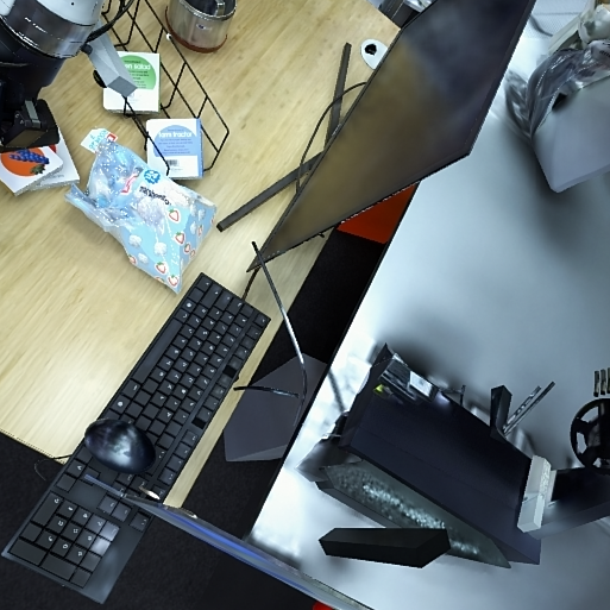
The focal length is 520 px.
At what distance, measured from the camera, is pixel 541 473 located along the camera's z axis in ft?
2.52

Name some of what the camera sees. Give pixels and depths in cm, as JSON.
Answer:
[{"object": "black monitor", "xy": [475, 23], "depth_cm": 75.7}, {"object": "black keyboard", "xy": [194, 362], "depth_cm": 74.4}, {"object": "black computer mouse", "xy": [105, 440], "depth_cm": 63.3}]

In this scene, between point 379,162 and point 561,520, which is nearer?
point 379,162

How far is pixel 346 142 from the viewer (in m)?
0.88

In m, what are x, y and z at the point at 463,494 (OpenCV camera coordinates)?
(0.237, 0.283, 0.752)

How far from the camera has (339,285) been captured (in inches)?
74.73

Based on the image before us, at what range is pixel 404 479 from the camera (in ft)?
2.37

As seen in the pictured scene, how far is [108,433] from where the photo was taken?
0.64 meters

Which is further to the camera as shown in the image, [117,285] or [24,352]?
[117,285]

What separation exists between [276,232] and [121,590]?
1055 mm

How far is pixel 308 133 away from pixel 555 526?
0.84 m

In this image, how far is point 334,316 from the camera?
72.63 inches

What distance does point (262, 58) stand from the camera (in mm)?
1085

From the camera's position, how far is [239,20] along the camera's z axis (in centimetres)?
109.5

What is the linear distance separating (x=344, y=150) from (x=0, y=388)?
615mm

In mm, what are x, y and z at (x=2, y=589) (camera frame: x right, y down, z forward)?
(-715, 674, 1213)

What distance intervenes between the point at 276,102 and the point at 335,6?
35.6 cm

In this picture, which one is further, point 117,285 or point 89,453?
point 117,285
